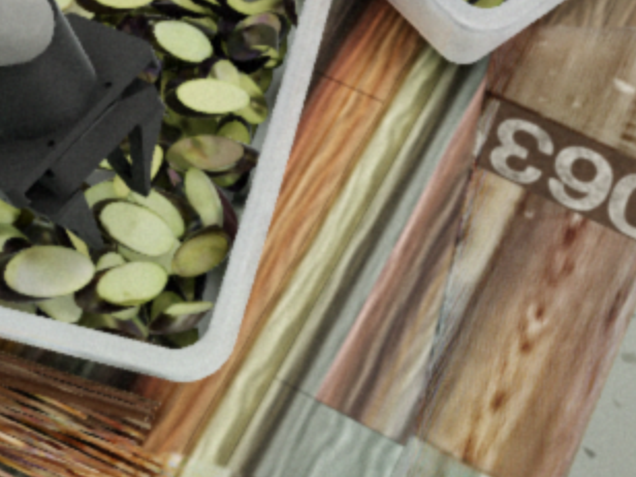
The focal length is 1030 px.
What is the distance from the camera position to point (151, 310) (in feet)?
1.94

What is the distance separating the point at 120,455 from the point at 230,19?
0.923 feet

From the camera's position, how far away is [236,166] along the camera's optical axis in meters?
0.60

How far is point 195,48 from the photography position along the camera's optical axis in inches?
25.56

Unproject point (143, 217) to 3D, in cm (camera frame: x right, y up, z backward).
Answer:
(-9.8, 1.2, -57.6)

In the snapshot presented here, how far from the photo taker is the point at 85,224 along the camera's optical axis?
0.52 m

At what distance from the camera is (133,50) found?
1.615ft

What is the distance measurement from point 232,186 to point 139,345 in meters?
0.16

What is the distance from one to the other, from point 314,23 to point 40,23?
217 millimetres

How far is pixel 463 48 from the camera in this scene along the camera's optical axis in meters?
0.67

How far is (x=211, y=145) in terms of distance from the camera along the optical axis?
0.60 metres

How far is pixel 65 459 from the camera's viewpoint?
58.5 centimetres

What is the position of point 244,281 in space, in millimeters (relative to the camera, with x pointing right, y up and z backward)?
(-39, -22, -543)
